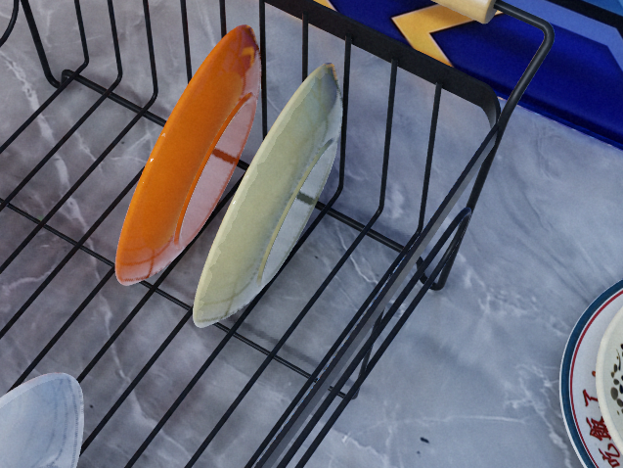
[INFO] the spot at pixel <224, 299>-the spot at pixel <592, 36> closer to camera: The spot at pixel <224, 299>
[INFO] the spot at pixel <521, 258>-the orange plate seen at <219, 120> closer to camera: The orange plate seen at <219, 120>
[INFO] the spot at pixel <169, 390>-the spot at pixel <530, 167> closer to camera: The spot at pixel <169, 390>
